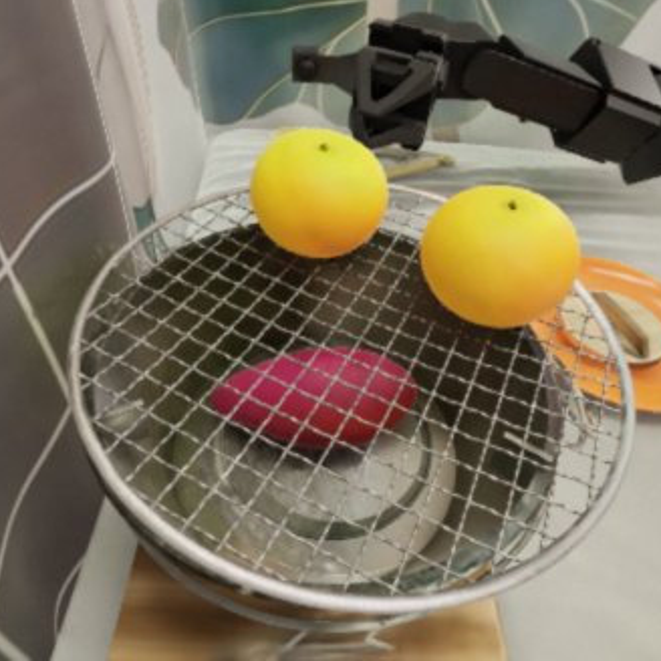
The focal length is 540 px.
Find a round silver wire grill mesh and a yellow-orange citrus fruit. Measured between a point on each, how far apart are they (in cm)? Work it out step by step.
Round silver wire grill mesh: at (591, 518), depth ≈ 19.6 cm
Yellow-orange citrus fruit: at (299, 212), depth ≈ 26.5 cm
Difference in the image plane ≈ 16.4 cm
Depth difference = 26.5 − 19.6 = 6.9 cm
Total distance = √(difference in the image plane² + depth difference²) = √(16.4² + 6.9²) = 17.8 cm
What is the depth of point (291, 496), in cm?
29.2
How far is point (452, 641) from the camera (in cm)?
29.0
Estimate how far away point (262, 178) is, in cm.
27.3
